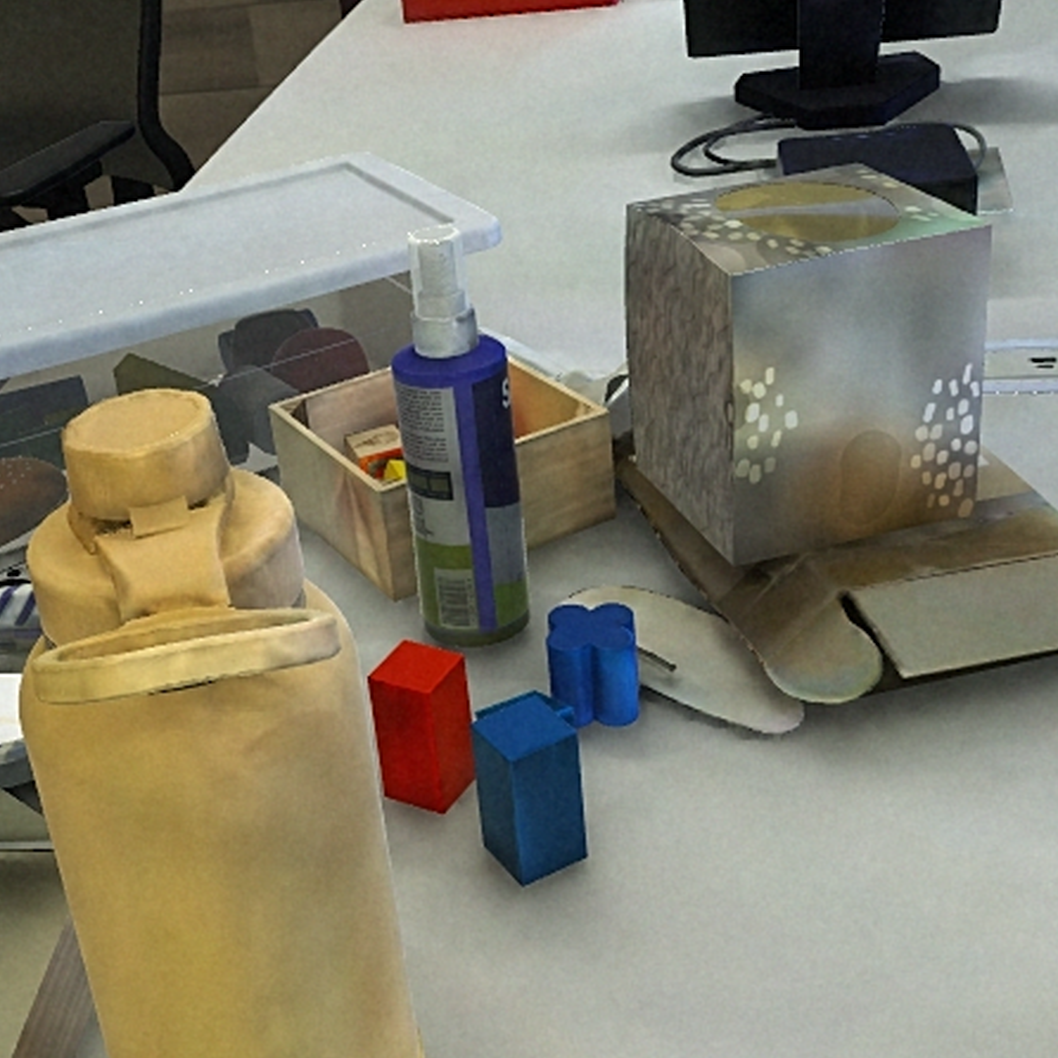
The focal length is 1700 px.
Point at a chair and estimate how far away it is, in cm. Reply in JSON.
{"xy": [32, 27], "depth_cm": 227.2}
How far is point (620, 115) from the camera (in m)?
1.528
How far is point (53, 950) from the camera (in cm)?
57.9
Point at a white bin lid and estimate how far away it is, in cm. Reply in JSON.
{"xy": [122, 269], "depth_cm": 97.6}
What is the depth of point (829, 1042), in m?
0.552
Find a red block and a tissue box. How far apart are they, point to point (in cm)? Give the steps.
Red block: pixel (428, 776), depth ≈ 67.9 cm
Tissue box: pixel (746, 311), depth ≈ 66.5 cm
Difference in the image plane ≈ 22.1 cm
Depth difference = 67.9 - 66.5 = 1.4 cm
Straight-line distance = sqrt(difference in the image plane^2 + depth difference^2) = sqrt(22.1^2 + 1.4^2) = 22.1 cm
